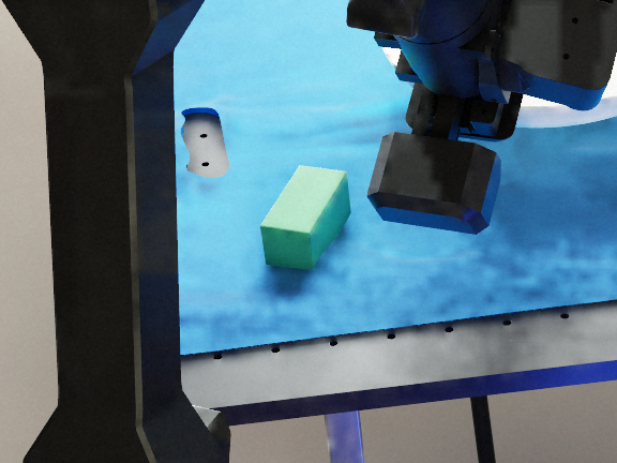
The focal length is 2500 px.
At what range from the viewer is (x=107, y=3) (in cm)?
90.9

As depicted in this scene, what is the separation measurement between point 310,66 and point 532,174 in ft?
0.597

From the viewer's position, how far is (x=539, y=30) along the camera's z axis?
1.242 metres

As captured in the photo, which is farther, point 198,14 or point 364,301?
point 198,14

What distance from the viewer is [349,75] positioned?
149.1cm

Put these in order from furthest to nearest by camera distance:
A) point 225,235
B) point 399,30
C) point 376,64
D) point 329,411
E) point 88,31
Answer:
1. point 376,64
2. point 225,235
3. point 329,411
4. point 399,30
5. point 88,31

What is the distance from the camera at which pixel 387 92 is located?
1.470 metres

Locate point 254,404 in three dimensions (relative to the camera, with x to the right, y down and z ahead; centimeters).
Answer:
(-2.7, 8.7, 125.2)

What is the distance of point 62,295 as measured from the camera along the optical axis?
97.6cm

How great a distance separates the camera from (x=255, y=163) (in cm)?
142.3

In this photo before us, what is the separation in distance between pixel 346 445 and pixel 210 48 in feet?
0.902

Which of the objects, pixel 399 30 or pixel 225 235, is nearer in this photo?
pixel 399 30

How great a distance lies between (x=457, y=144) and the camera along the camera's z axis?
1.260 meters

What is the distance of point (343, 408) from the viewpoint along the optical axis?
125.8cm

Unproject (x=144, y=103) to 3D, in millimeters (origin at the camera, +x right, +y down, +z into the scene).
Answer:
(-62, -48, 938)

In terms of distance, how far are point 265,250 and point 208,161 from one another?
12.0 centimetres

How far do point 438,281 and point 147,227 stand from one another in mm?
376
